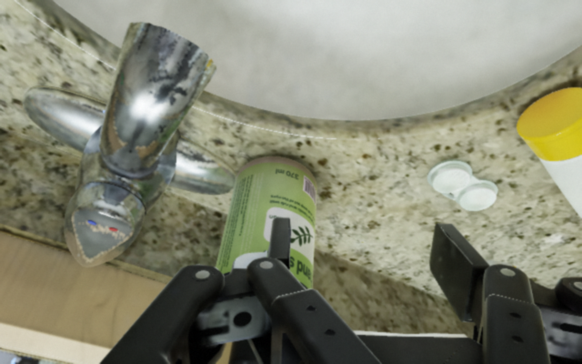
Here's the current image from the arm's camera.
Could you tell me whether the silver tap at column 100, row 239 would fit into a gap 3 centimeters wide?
no
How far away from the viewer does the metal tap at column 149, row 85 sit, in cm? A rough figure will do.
18 centimeters
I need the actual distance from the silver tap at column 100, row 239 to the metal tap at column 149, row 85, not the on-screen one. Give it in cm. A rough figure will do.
7 centimeters
